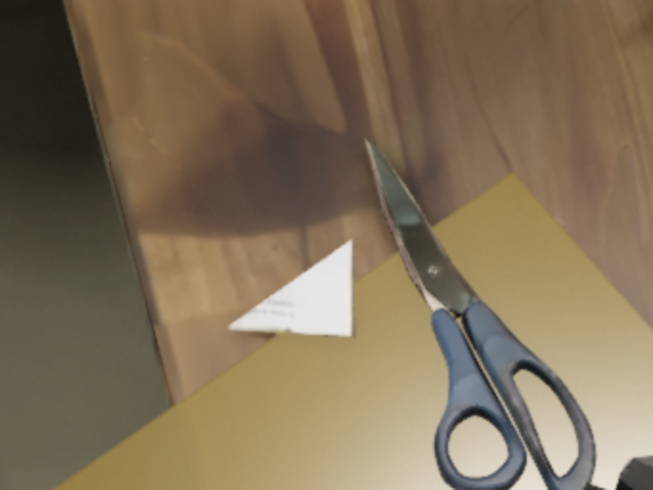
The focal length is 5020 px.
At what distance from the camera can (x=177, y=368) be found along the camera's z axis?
2156 mm

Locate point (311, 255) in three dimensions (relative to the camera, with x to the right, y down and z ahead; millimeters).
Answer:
(-7, 5, 2183)

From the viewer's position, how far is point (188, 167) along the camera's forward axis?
220.2 cm

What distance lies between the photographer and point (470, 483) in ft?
6.956

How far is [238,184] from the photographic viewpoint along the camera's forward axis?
2.199m

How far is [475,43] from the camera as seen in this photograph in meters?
2.235

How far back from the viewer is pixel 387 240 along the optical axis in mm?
2187

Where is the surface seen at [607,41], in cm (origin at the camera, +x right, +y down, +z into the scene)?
(12.5, -9.1, 223.7)

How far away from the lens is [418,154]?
86.92 inches

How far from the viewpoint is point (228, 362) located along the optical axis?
2158 millimetres
